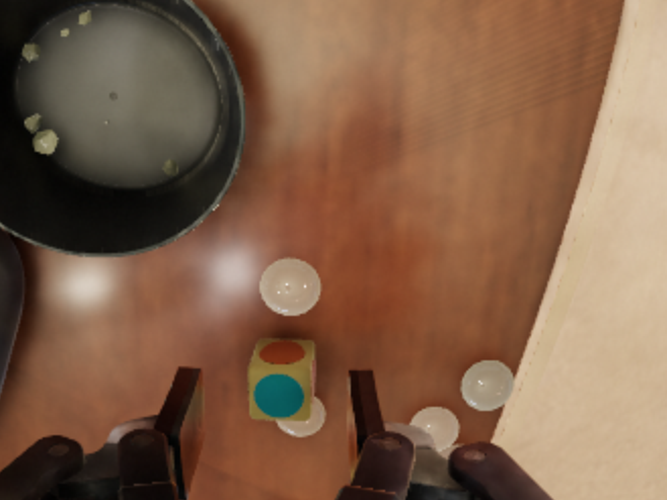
What's the depth to the black measuring cup at column 122, row 138 in centimeters? Format: JSON

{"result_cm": 20.6}

Please tell me the depth of the die at column 288, row 371 as seen from the camera. Report lengths in centimeters. Format: JSON

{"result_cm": 20.8}

Say the depth of point column 157, row 152. Report lengths in centimeters. Format: JSON

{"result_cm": 20.8}

Point column 7, row 211 — depth in centimeters? Format: JSON

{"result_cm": 17.9}

Is the camera closer to point column 65, row 17 than to point column 426, row 498? Format: JSON

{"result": false}

camera to point column 25, row 69 distance pls
Report lengths in centimeters. Format: JSON

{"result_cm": 19.8}

Determine whether point column 645, row 490 is located at a distance greater than 60 cm from the camera. Format: JSON

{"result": false}

Please tell me the depth of point column 544, row 312 as seen from the camera. Report lengths in centimeters. Format: JSON

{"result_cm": 22.9}

